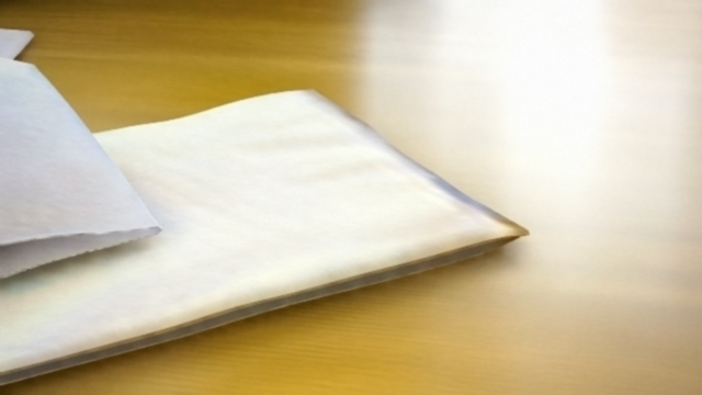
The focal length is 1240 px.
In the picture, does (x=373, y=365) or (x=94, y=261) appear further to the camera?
(x=94, y=261)

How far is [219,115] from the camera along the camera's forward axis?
385mm

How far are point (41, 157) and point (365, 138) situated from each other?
98 millimetres

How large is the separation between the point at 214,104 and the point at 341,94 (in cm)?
4.3

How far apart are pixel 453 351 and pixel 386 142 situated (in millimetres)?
105

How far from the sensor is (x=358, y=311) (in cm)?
29.3

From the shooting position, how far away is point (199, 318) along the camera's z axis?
278 millimetres

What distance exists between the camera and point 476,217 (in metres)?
0.32

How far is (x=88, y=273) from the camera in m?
0.29

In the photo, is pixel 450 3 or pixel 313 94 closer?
pixel 313 94

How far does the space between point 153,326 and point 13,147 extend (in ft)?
0.24

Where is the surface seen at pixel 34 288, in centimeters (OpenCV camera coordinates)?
(-7.3, 2.1, 28.5)

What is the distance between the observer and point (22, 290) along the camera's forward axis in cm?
28.4

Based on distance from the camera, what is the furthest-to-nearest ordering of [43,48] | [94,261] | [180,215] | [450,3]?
[450,3] → [43,48] → [180,215] → [94,261]

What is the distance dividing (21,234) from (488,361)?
0.362ft

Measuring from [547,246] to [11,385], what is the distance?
0.14 m

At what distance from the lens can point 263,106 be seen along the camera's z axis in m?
0.39

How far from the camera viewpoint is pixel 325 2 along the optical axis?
20.02 inches

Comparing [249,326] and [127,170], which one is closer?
[249,326]

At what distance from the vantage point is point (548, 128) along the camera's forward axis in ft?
1.28

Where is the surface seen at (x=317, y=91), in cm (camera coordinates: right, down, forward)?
(-1.1, -3.6, 41.9)

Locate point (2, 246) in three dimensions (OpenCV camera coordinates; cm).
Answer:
(-8.2, 1.1, 29.0)

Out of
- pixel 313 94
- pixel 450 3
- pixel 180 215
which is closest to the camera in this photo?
pixel 180 215
